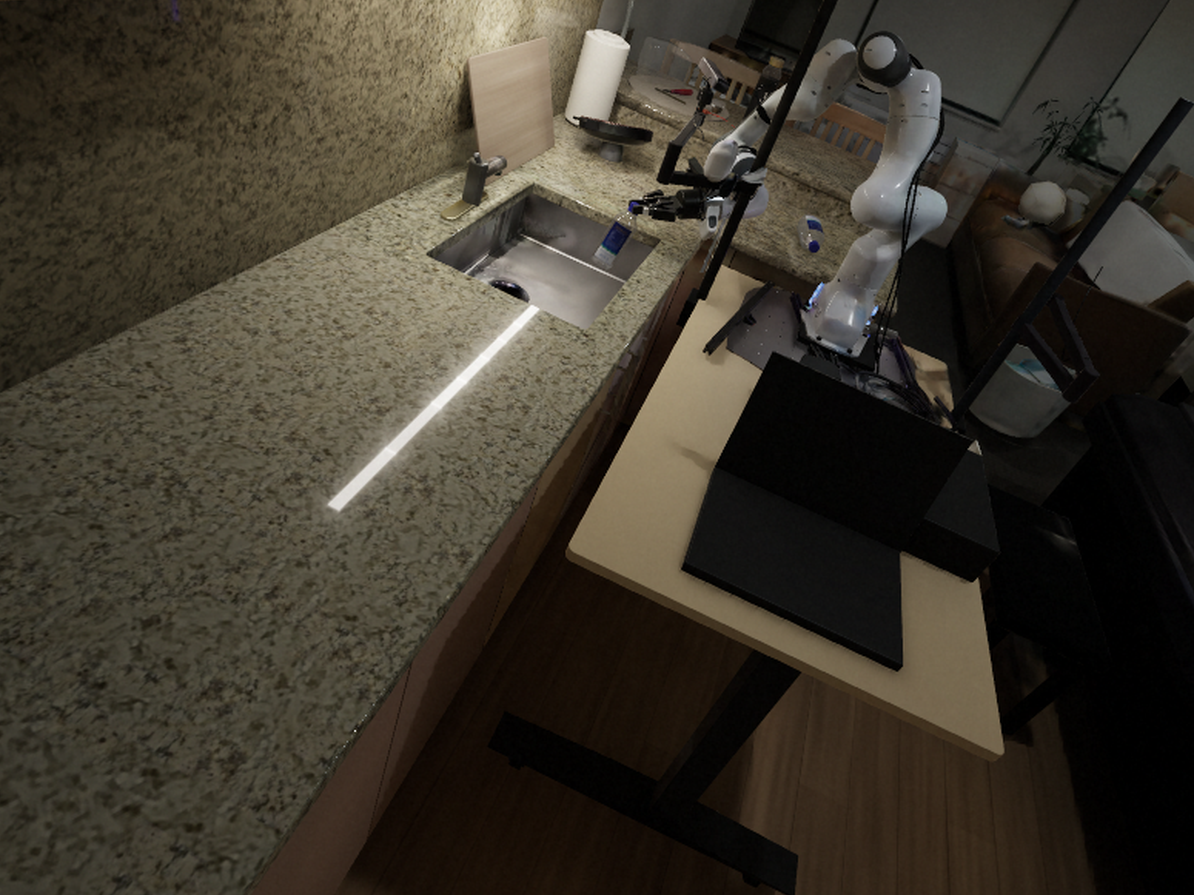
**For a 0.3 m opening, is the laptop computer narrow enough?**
No.

